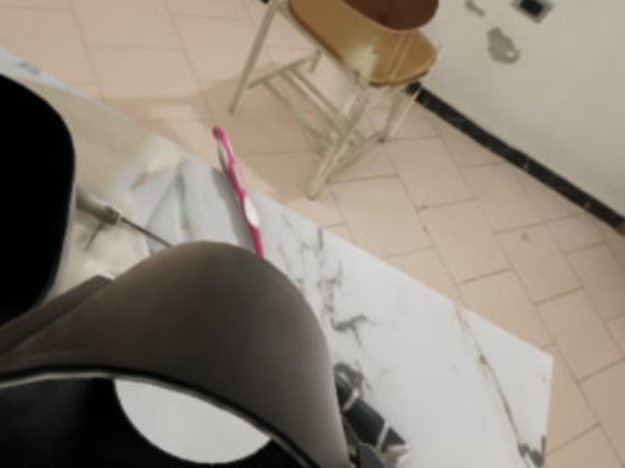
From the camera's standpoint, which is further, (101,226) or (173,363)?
(101,226)

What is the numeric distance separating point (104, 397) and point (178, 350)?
10.5 cm

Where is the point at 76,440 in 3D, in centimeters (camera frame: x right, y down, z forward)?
(-7.5, 6.6, 16.5)

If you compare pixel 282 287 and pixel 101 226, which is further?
pixel 101 226

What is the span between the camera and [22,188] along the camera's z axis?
33.7 cm

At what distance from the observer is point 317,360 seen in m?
0.127

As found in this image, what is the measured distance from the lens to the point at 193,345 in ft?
0.278

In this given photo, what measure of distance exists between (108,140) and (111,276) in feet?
0.412

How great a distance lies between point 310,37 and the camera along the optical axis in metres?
1.626

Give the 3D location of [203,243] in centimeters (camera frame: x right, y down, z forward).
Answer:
(-3.1, 0.3, 15.6)

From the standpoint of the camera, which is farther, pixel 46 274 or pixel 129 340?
pixel 46 274

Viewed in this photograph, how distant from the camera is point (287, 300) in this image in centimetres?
13.9

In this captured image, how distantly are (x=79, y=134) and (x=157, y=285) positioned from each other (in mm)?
384

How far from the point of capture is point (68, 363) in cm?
7.0

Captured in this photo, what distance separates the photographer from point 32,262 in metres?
0.358

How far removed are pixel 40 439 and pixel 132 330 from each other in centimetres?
7.5

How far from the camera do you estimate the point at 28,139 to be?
0.305 metres
